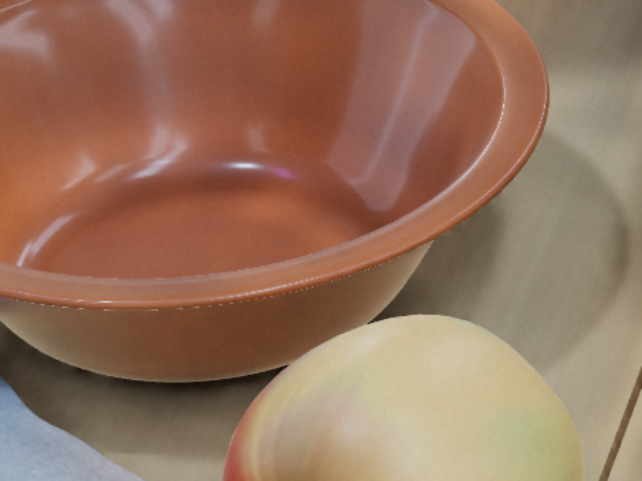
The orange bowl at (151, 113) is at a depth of 1229 mm.
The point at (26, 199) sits 1212 mm from the camera.
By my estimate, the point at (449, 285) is 1187 mm from the camera.
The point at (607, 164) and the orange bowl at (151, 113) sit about 108 mm from each other.
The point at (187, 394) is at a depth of 1156 mm.
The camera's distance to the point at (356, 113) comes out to 1216 mm.
